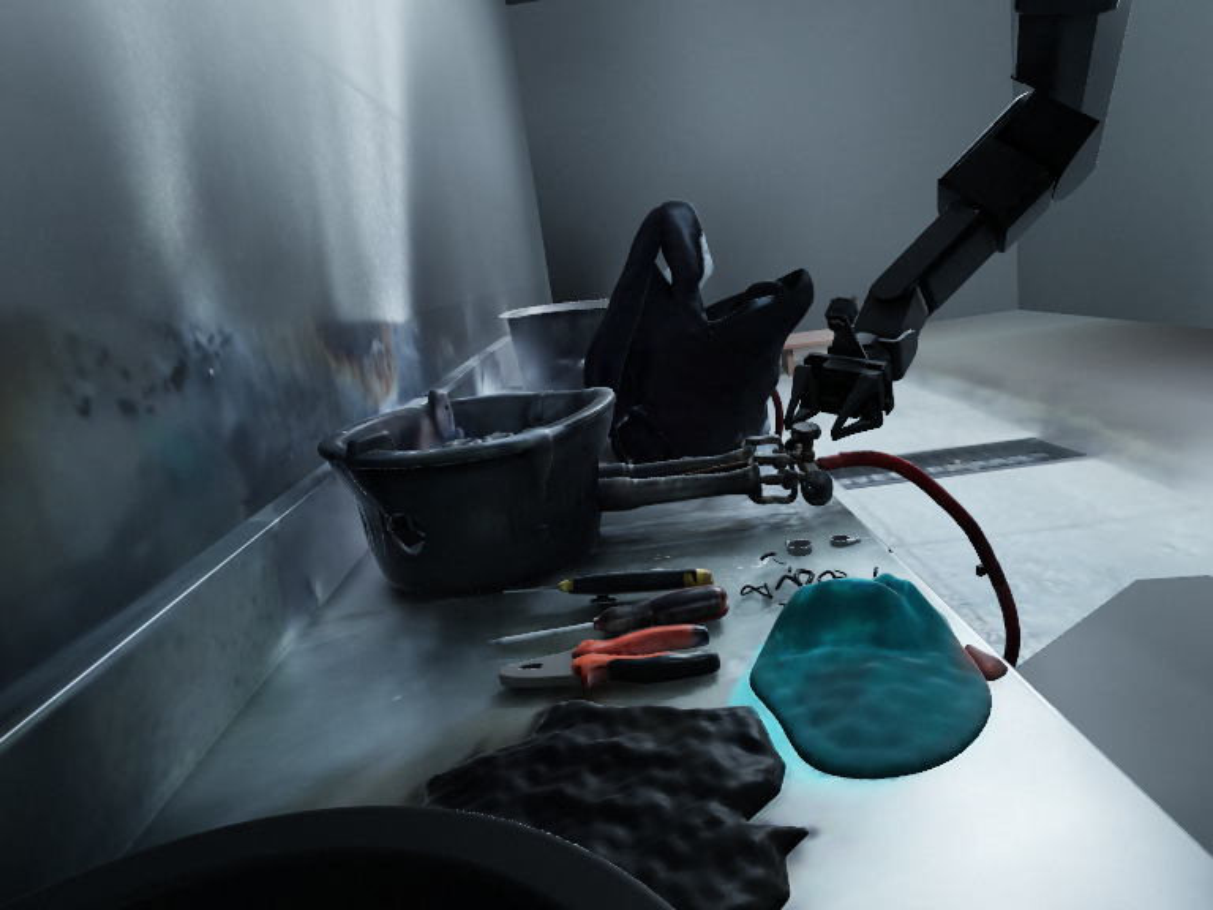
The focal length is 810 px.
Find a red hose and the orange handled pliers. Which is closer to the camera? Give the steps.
Red hose: at (850, 457), depth ~ 90.9 cm
Orange handled pliers: at (643, 661), depth ~ 59.6 cm
Depths: 59.6 < 90.9
Answer: orange handled pliers
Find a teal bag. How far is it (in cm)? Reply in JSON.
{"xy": [882, 714], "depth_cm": 49.8}
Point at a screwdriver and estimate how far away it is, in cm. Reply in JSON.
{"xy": [678, 612], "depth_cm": 67.1}
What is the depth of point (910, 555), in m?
1.90
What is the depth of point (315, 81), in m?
1.19
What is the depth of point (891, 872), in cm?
39.5
